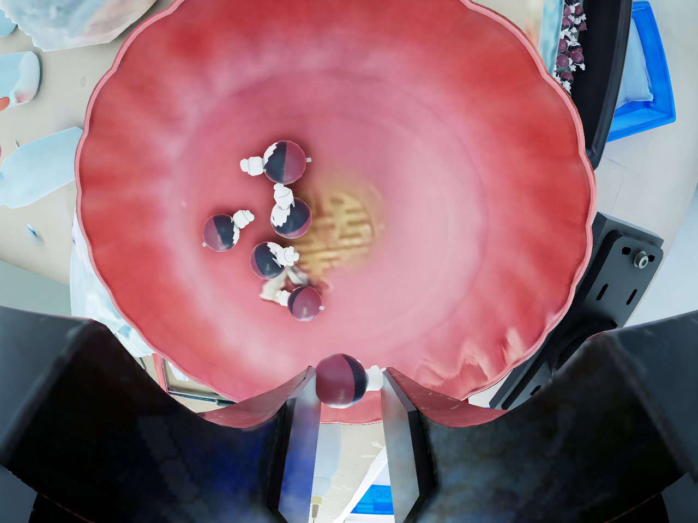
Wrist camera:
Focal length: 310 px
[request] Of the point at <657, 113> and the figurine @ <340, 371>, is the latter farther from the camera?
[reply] no
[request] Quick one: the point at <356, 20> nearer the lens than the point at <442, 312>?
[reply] yes
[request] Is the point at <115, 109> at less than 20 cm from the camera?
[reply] yes
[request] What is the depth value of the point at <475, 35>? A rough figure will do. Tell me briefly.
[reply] Estimated at 7 cm.
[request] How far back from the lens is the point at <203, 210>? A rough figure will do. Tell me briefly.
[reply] It's roughly 16 cm from the lens.
